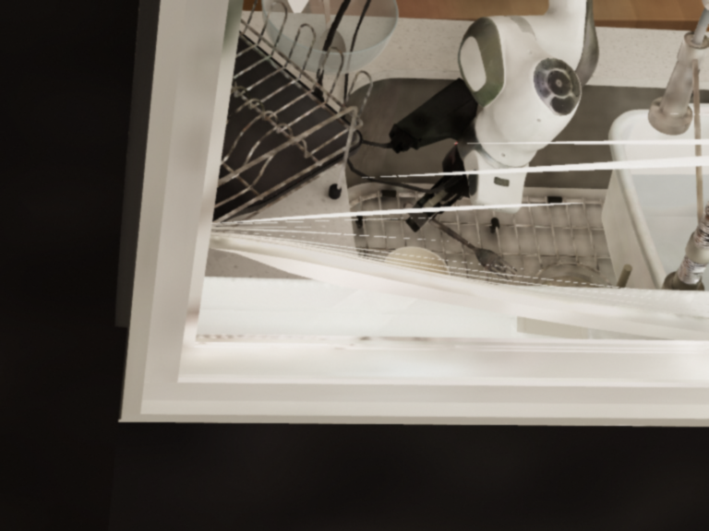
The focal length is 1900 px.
Operator: What is the distance between the camera and the dish drying rack @ (261, 142)?
[A] 2.29 m
[B] 1.45 m
Robot: A
Operator: How far is it from the tap spout @ (675, 89) over to the dish drying rack @ (261, 142)?
[A] 1.92 m
[B] 0.98 m
[C] 0.25 m
[D] 0.50 m
Robot: D
Operator: Compare the depth of the sink grid @ (496, 223) and the tap spout @ (675, 89). Which is farther?
[A] the tap spout
[B] the sink grid
Robot: B
Operator: I'm trying to figure out if the spot at (510, 8) or the spot at (544, 104) is closer to the camera. Which?
[A] the spot at (510, 8)
[B] the spot at (544, 104)
Robot: B
Operator: Can you tell how far the spot at (516, 466) is from the camera?
[A] 1.02 m
[B] 2.00 m
Robot: B
Operator: Find the depth of the spot at (497, 41).
[A] 1.37 m
[B] 0.82 m
[C] 2.30 m
[D] 0.49 m
Robot: C
Operator: depth from camera for the spot at (357, 499)
[A] 2.02 m
[B] 3.77 m
Robot: A
Operator: Give the depth of the spot at (474, 11) relative to the camera.
[A] 0.27 m
[B] 1.31 m
[C] 0.60 m
[D] 2.85 m
Robot: D
